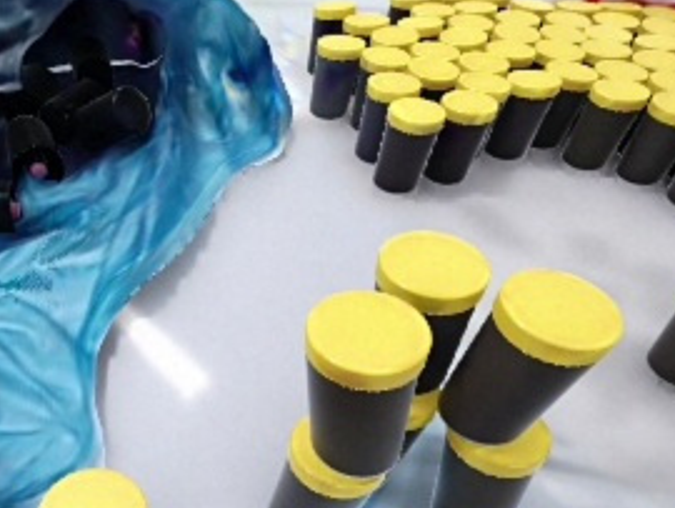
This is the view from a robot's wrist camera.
Input: The surface at (x=38, y=131) closer than 70 cm to the lens?
Output: yes
Input: I'd like to know which is nearer the camera: the surface at (x=436, y=376) or the surface at (x=598, y=153). Tell me briefly.
Output: The surface at (x=436, y=376) is nearer the lens.
Input: Who's farther from the camera here, the surface at (x=478, y=53) or the surface at (x=288, y=326)? Tell me briefly.
Output: The surface at (x=478, y=53) lies farther out.
